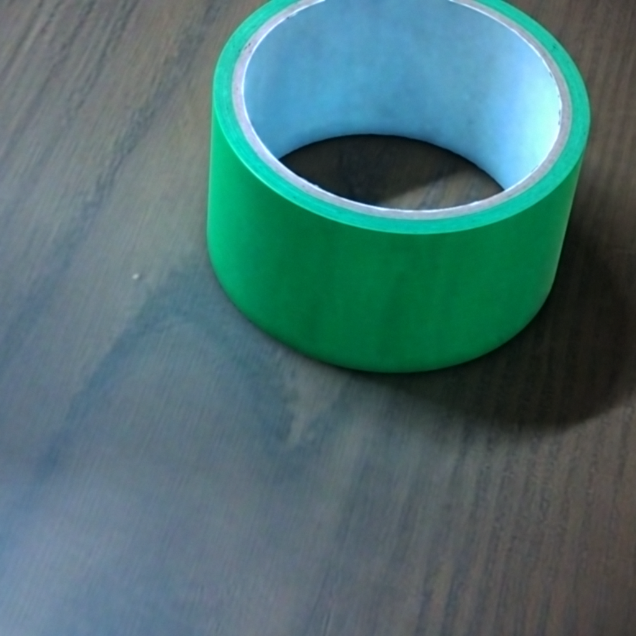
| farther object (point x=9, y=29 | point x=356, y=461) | point x=9, y=29 |
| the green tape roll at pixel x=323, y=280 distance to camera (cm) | 45 |
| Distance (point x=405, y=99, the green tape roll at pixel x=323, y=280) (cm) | 8 |
